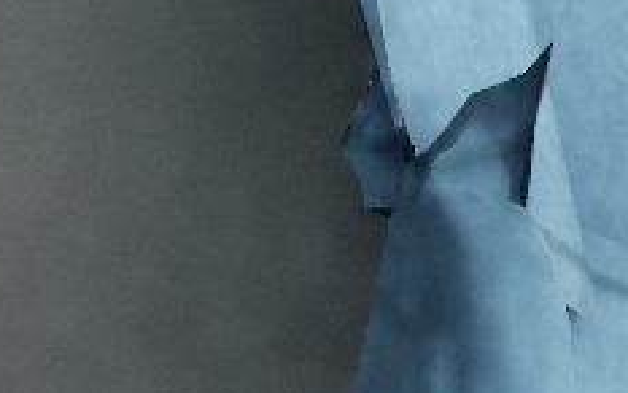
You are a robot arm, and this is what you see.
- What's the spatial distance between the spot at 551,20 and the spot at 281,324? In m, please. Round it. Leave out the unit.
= 0.06
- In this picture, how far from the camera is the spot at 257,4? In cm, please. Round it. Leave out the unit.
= 18
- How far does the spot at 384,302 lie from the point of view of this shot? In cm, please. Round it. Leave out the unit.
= 10
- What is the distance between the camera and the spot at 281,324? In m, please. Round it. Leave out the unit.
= 0.17
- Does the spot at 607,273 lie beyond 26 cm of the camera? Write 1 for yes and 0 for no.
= 0
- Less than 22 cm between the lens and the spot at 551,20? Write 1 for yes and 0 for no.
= 1
